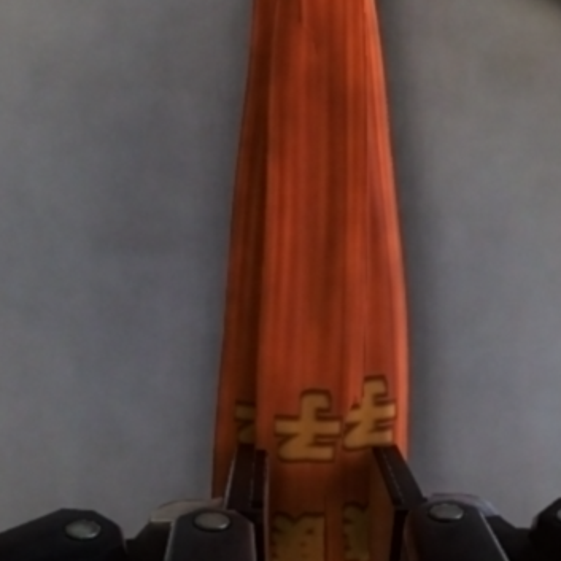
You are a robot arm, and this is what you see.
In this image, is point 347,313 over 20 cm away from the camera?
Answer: No.
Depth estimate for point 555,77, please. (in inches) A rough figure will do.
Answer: 5 in.
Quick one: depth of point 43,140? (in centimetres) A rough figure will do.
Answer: 14 cm.
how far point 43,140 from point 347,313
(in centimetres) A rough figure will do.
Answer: 9 cm.
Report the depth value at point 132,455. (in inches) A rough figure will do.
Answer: 5 in.
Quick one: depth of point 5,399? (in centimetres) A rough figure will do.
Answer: 14 cm.
